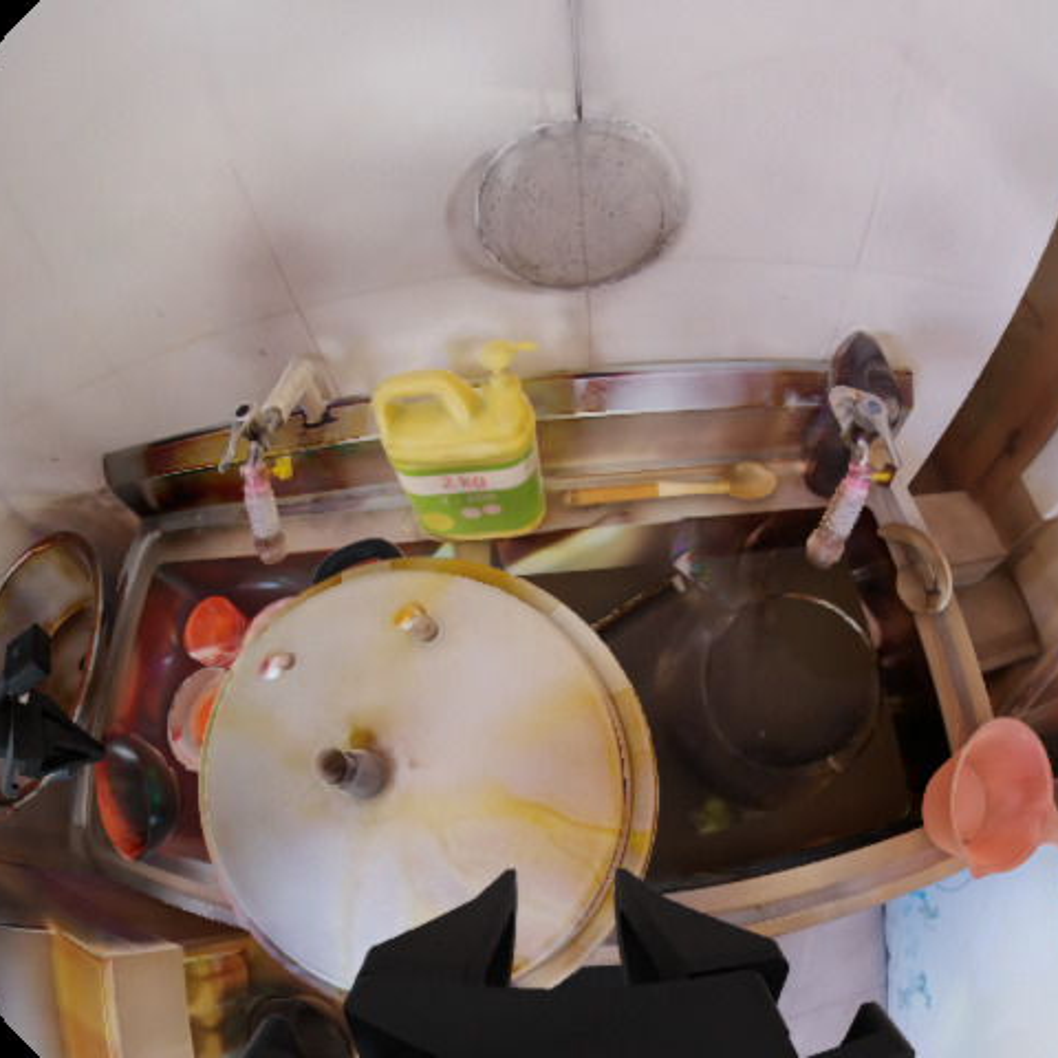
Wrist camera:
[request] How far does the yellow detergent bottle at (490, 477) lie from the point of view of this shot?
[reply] 49.7 cm.
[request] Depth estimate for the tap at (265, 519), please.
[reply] 45.4 cm.
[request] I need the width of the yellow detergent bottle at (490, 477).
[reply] 14.5 cm.
